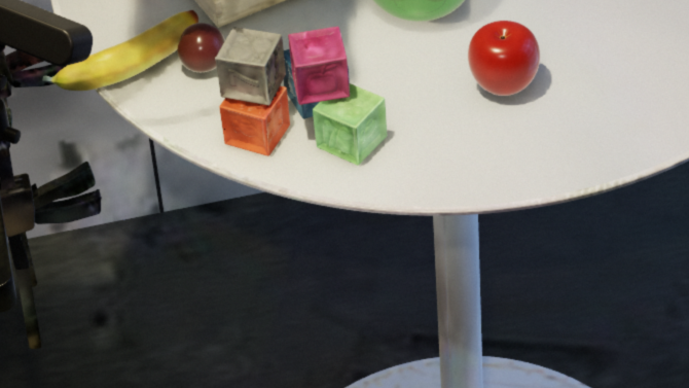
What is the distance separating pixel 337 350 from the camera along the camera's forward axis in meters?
3.646

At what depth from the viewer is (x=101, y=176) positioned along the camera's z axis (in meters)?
3.808

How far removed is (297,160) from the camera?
7.889 ft

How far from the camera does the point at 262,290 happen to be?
3.748 m

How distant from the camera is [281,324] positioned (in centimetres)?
369.2

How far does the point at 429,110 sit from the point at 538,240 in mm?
1376

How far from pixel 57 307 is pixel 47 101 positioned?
337 mm

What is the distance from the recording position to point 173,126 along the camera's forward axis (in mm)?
2453

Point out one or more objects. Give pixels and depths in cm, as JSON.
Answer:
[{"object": "grey block", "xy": [248, 60], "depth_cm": 235.9}, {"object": "pink block", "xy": [322, 67], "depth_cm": 235.6}, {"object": "orange block", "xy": [238, 127], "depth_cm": 240.3}, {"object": "dark red fruit", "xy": [194, 43], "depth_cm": 247.6}, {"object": "yellow banana", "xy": [172, 29], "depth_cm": 251.3}, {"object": "green block", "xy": [363, 116], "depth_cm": 236.7}]

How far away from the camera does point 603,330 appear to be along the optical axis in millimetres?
3644

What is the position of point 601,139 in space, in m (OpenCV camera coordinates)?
(0.266, -0.056, 2.402)

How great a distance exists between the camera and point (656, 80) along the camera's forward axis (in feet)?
8.078

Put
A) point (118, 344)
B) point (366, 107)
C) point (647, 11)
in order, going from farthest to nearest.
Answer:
1. point (118, 344)
2. point (647, 11)
3. point (366, 107)

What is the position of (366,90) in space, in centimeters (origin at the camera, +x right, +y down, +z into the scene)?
(2.4, -11.1, 247.7)

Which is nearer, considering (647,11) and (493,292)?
(647,11)

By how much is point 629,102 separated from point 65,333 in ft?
4.928

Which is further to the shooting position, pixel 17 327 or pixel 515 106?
pixel 17 327

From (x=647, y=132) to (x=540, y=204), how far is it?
6.02 inches
